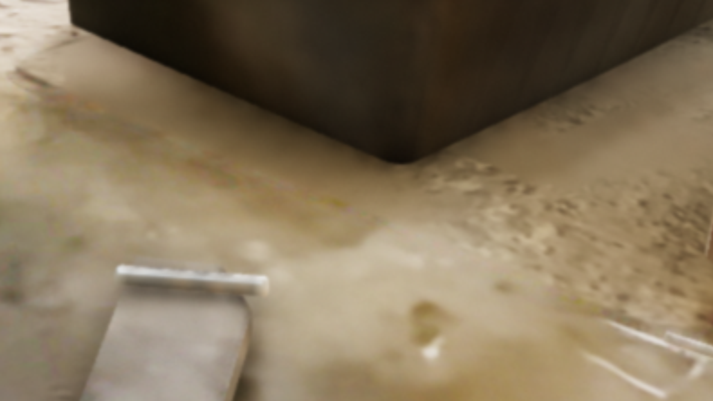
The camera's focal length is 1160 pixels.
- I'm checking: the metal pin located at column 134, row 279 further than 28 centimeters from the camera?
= yes
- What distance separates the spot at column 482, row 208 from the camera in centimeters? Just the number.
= 50.1
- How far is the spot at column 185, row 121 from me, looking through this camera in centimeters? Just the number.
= 56.4
